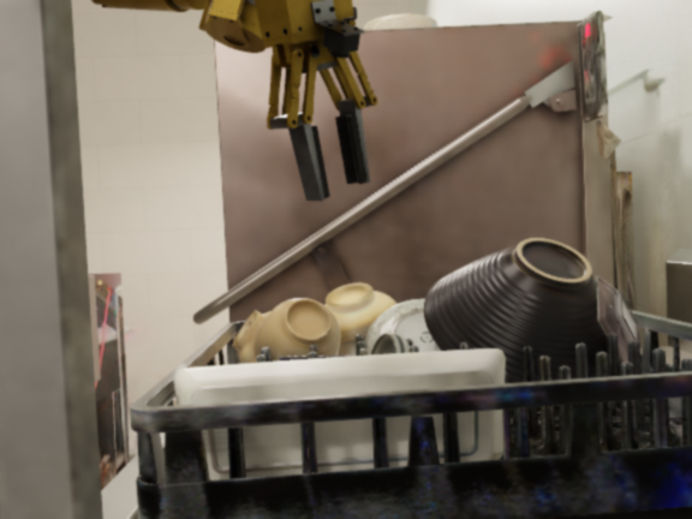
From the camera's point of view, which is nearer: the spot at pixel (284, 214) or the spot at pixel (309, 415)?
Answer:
The spot at pixel (309, 415) is in front.
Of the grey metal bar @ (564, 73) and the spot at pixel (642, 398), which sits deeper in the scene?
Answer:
It's the grey metal bar @ (564, 73).
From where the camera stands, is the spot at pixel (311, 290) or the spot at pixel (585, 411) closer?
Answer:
the spot at pixel (585, 411)
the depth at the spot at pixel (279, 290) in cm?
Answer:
Maybe 108.3 cm.
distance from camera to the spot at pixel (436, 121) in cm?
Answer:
It's about 107.8 cm away.
